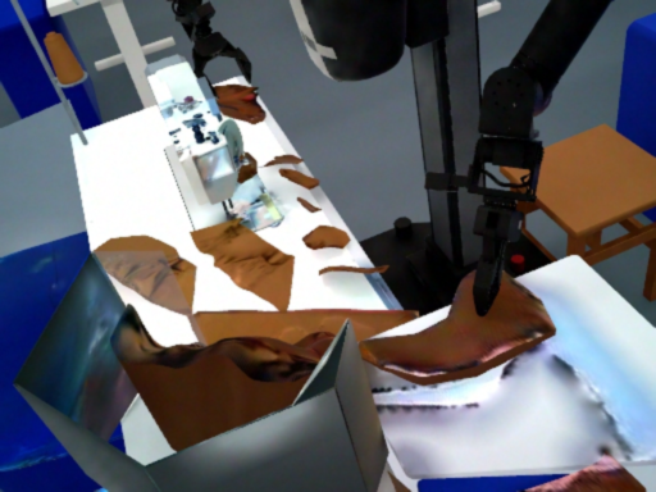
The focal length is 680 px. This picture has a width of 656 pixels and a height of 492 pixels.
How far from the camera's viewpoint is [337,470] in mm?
879

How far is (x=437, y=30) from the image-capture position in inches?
51.98

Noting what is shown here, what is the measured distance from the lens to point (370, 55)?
1.257 metres

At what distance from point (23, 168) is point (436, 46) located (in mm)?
1485

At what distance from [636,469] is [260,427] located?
0.537 metres

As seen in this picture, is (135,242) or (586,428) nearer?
(586,428)

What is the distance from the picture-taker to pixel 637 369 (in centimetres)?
98.8

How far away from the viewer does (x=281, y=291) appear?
1.318m

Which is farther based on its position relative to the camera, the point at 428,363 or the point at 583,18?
the point at 428,363

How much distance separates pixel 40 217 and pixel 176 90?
741 millimetres

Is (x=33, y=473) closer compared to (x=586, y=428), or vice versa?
(x=586, y=428)

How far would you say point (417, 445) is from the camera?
3.165 feet

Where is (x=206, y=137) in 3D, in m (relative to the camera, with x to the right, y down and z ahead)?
(-0.244, -0.218, 1.381)

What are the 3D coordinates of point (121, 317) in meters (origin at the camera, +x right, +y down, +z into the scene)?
(-0.329, 0.113, 1.089)

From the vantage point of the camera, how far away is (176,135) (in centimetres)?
142.7

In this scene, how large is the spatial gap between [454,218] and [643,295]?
80.8 cm

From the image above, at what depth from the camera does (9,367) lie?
1.441 metres
